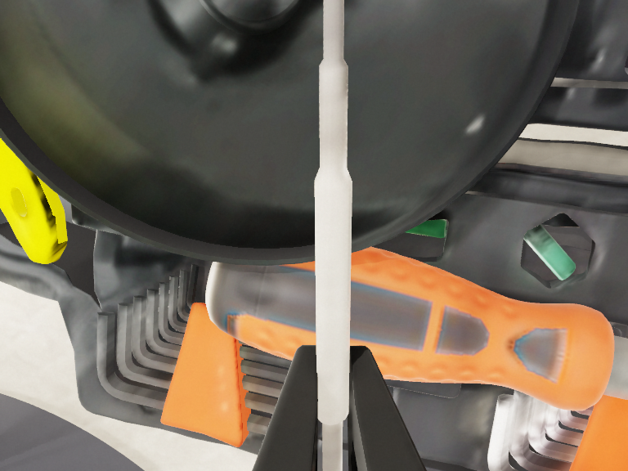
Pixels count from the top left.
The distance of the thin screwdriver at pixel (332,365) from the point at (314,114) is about 3.8 in.
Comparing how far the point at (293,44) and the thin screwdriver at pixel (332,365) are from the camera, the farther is the point at (293,44).
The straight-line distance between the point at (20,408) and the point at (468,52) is 8.9 in.
